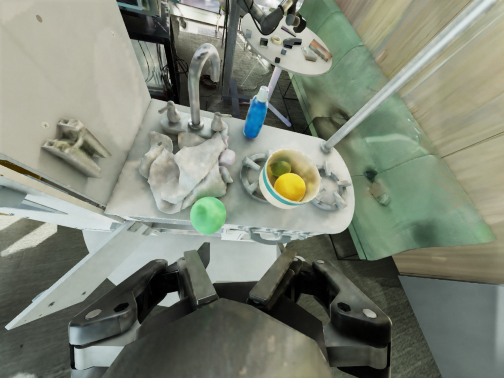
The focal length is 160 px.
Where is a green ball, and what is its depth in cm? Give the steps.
Position in the image: (206, 218)
Opposite edges: (208, 196), (208, 234)
Apparent size = 234 - 196 = 38 px
Physical size ≈ 6.8 cm
Distance from the camera = focal length * physical size / apparent size = 160 * 6.8 / 38 = 28.6 cm
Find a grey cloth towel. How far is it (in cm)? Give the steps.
Position in the image: (203, 160)
Opposite edges: (146, 178), (227, 148)
Apparent size = sqrt((227 - 146)^2 + (178 - 148)^2) = 86 px
Physical size ≈ 17.6 cm
Distance from the camera = focal length * physical size / apparent size = 160 * 17.6 / 86 = 32.7 cm
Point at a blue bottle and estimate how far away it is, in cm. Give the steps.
Position in the image: (257, 117)
Opposite edges: (248, 137), (260, 102)
Apparent size = sqrt((260 - 248)^2 + (137 - 102)^2) = 37 px
Physical size ≈ 9.4 cm
Distance from the camera = focal length * physical size / apparent size = 160 * 9.4 / 37 = 40.6 cm
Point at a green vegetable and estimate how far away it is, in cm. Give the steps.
Position in the image: (285, 167)
Opposite edges: (271, 171), (289, 164)
Apparent size = sqrt((289 - 271)^2 + (171 - 164)^2) = 19 px
Physical size ≈ 4.3 cm
Distance from the camera = focal length * physical size / apparent size = 160 * 4.3 / 19 = 36.2 cm
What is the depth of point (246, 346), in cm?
3.7
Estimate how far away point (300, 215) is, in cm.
38.9
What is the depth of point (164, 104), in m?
0.410
